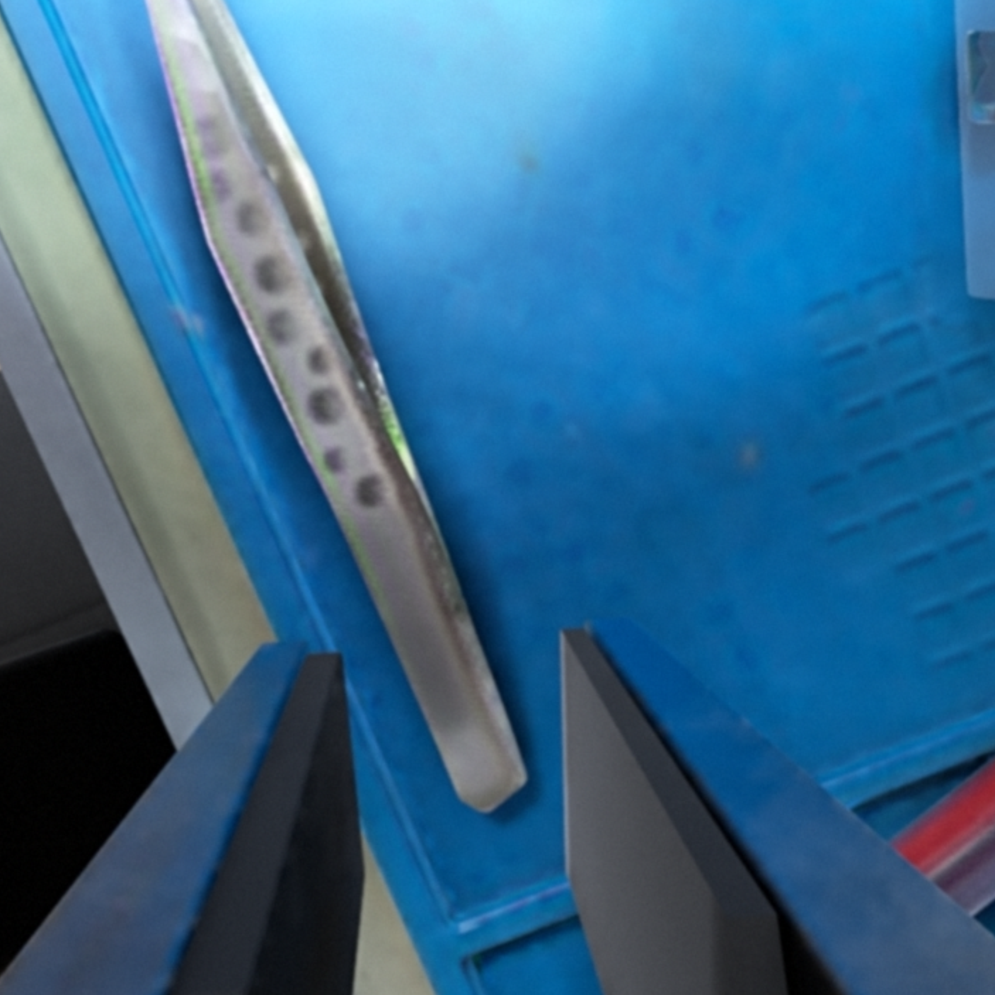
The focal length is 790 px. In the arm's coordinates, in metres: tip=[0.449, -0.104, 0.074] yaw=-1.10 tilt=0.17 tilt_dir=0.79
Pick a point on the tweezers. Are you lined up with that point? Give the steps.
Tweezers: at (415, 576)
Spot straight below the gripper: (459, 671)
Gap right in the image: about -0.005 m
Gap up in the image: about 0.014 m
Image right, in the arm's axes = (cos(yaw), sin(yaw)) = (cos(-1.10), sin(-1.10)) = (0.454, -0.891)
Image up, in the arm's axes = (-sin(yaw), cos(yaw)) = (0.891, 0.454)
Move = gap right * image right + gap up * image up = -0.005 * (0.454, -0.891) + 0.014 * (0.891, 0.454) = (0.010, 0.011) m
New position = tip + move = (0.449, -0.104) + (0.010, 0.011) = (0.459, -0.093) m
Length of the move = sqrt(0.010^2 + 0.011^2) = 0.015 m
Lined up (within 0.02 m)? 0.015 < 0.02, so yes
